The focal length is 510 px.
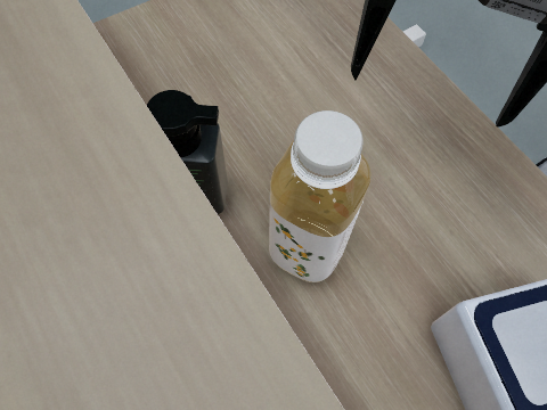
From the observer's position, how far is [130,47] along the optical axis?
0.554 m

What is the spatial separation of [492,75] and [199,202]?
1.483 metres

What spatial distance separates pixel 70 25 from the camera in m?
0.207

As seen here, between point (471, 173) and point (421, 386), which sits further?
point (471, 173)

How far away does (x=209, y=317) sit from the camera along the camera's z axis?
15.6 centimetres

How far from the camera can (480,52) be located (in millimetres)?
1491

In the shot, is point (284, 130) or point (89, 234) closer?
point (89, 234)

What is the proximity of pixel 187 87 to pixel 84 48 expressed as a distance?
335 millimetres

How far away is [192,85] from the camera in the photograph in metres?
0.532

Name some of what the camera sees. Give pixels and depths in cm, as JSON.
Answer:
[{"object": "drink bottle", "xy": [312, 255], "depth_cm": 37.4}, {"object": "white block", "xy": [496, 346], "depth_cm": 35.1}]

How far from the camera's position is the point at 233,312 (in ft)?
0.516

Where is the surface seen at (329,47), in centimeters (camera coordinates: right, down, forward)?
(6.1, -17.2, 55.6)

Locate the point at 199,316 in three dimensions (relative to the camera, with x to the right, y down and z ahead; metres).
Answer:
(-0.023, 0.034, 0.157)

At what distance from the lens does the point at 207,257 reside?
165mm

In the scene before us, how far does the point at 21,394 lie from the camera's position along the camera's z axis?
14.6cm

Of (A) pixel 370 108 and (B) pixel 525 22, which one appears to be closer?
(A) pixel 370 108

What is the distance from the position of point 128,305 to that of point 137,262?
0.014m

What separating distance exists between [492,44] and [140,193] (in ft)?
5.150
